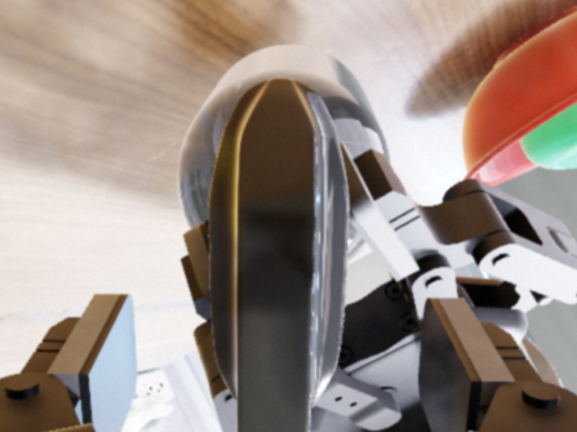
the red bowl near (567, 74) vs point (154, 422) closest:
The red bowl near (567, 74).
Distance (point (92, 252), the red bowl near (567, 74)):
0.266 m.
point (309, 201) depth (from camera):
0.152 m.
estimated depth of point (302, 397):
0.160 m.
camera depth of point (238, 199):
0.153 m.
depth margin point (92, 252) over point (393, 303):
0.196 m.
